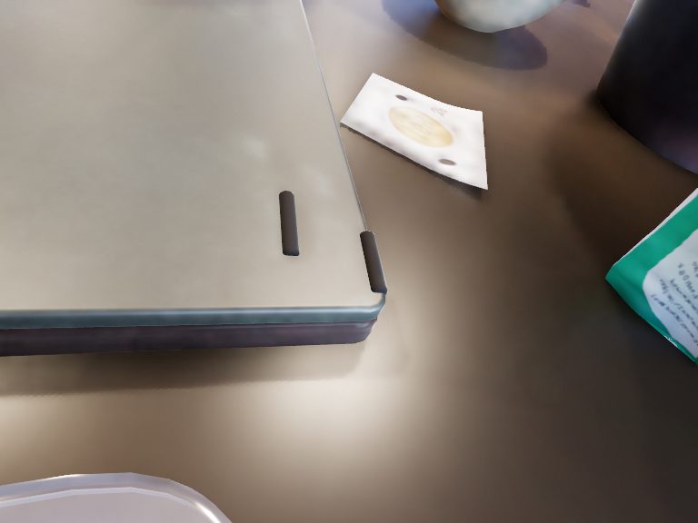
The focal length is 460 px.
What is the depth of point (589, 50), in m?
0.497
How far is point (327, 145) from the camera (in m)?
0.218
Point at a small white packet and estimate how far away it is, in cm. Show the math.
Location: (409, 123)
Opposite edges: (351, 104), (485, 151)
Span in the image = sqrt((485 - 351)^2 + (151 - 104)^2) = 142 px
Real span ≈ 8.8 cm
Depth = focal length * real span / span in the image = 460 * 8.8 / 142 = 28.5 cm
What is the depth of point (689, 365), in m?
0.216
